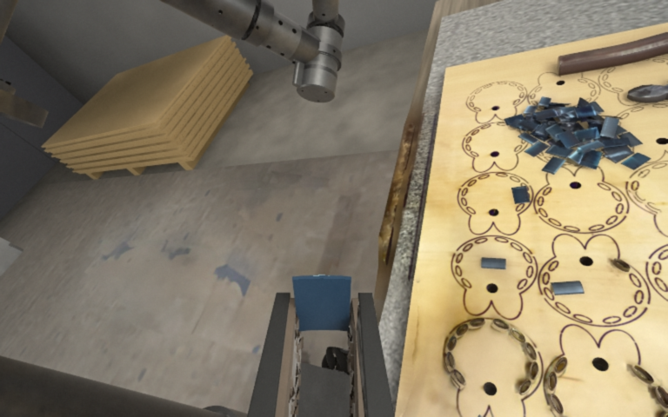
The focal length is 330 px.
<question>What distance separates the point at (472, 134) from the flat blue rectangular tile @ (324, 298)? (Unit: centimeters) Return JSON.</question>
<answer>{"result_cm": 46.2}</answer>
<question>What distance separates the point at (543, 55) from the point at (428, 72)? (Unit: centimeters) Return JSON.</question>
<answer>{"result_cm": 23.4}</answer>
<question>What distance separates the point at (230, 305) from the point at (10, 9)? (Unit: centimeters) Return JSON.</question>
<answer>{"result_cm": 169.5}</answer>
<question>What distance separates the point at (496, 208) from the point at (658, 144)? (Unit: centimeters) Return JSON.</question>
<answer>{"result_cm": 18.1}</answer>
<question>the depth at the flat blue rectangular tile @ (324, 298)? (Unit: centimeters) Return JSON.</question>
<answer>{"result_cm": 9.3}</answer>
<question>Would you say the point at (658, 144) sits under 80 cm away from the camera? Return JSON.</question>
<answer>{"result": true}</answer>
